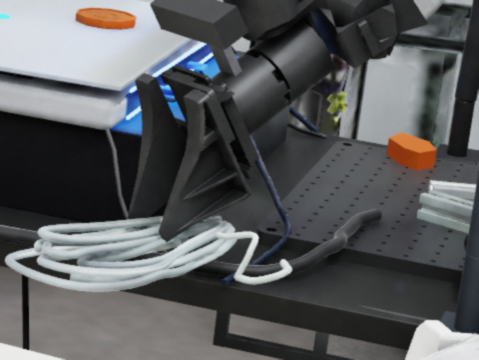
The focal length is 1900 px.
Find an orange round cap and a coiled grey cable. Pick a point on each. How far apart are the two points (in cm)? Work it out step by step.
Orange round cap: pixel (91, 15), depth ≈ 194.8 cm
Coiled grey cable: pixel (102, 264), depth ≈ 148.5 cm
Offset across the image ≈ 23.6 cm
Depth offset = 194.8 − 148.5 = 46.3 cm
Straight-line distance = √(offset across the image² + depth offset²) = √(23.6² + 46.3²) = 52.0 cm
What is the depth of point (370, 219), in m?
1.805
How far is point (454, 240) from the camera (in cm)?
179.4
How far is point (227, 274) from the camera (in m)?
1.656
